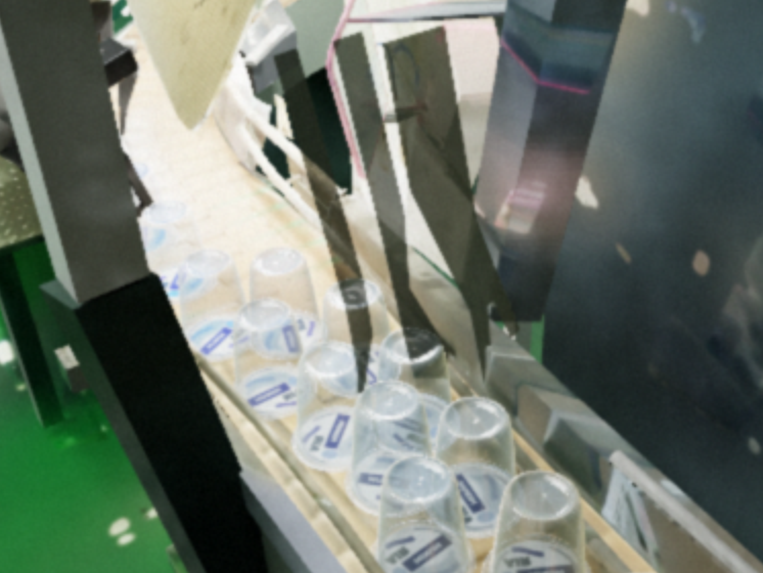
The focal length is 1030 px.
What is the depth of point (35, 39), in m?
0.497
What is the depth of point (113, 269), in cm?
58.4
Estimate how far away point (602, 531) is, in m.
0.678
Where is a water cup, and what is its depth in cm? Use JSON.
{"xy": [436, 557], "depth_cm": 62.8}
